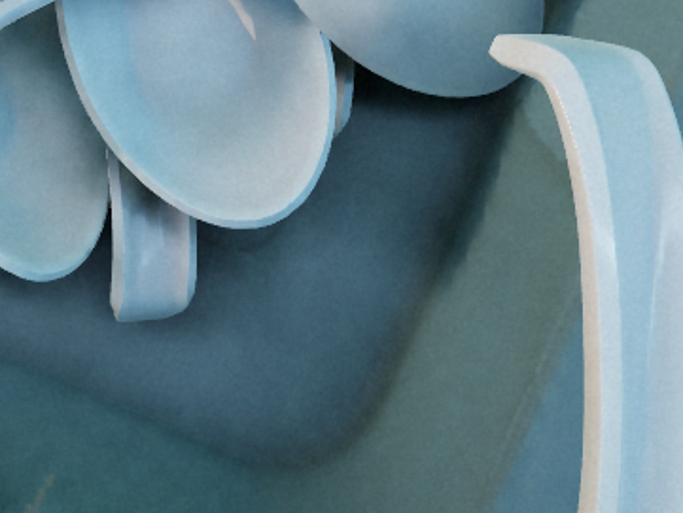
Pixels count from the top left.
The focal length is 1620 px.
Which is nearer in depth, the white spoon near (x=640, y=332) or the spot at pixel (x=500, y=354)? The white spoon near (x=640, y=332)
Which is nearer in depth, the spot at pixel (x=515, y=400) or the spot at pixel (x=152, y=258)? The spot at pixel (x=515, y=400)
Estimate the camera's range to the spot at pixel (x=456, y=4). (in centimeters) 25.7 centimeters
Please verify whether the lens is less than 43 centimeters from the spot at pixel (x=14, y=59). Yes
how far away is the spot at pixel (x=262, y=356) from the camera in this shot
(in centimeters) 28.6 centimeters
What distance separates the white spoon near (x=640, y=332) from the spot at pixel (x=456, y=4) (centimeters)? 13.3 centimeters
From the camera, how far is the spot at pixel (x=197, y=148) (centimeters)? 26.3 centimeters
